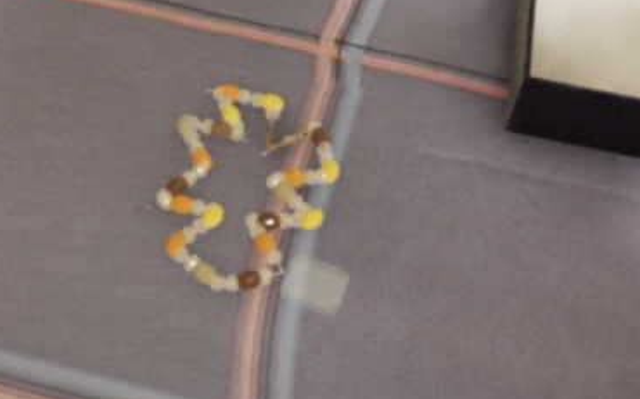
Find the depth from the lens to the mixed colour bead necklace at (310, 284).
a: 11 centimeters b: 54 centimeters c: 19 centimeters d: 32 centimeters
d
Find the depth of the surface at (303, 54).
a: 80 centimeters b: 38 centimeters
b
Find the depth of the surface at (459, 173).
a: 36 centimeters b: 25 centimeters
a
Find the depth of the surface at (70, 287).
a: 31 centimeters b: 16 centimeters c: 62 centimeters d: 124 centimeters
a
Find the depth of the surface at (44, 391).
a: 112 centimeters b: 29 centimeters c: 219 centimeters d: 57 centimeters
b
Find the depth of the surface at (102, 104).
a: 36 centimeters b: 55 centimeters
a
